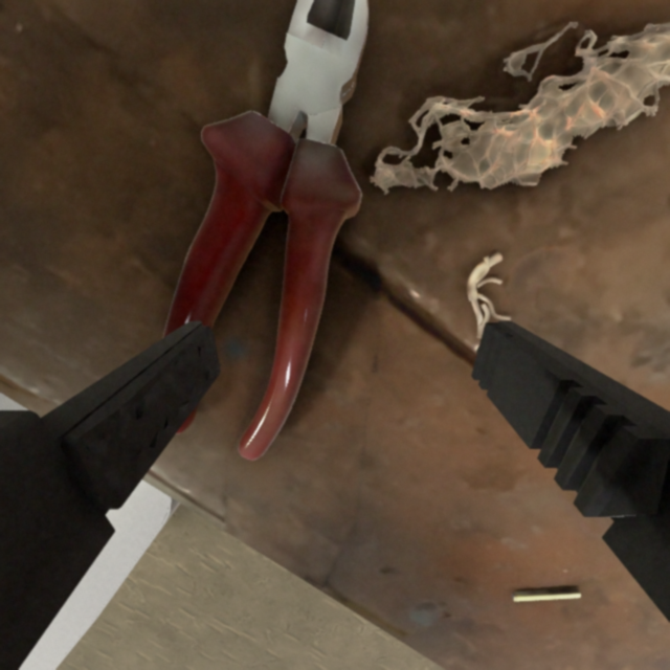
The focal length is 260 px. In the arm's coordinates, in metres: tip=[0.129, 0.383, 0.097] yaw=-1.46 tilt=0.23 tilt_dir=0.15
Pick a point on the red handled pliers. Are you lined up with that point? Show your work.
Red handled pliers: at (315, 65)
Going straight down, the gripper lands at: (345, 321)
Error right in the picture ≈ -0.009 m
Error up in the picture ≈ 0.079 m
Picture right, in the arm's axes = (cos(yaw), sin(yaw)) = (cos(-1.46), sin(-1.46)) = (0.111, -0.994)
Picture up, in the arm's axes = (-sin(yaw), cos(yaw)) = (0.994, 0.111)
Move = error right × picture right + error up × picture up = -0.009 × (0.111, -0.994) + 0.079 × (0.994, 0.111) = (0.078, 0.018) m
New position = tip + move = (0.129, 0.383) + (0.078, 0.018) = (0.207, 0.401) m
Length of the move = √(0.078² + 0.018²) = 0.080 m
Lined up (within 0.02 m)? 0.080 ≥ 0.02, so no
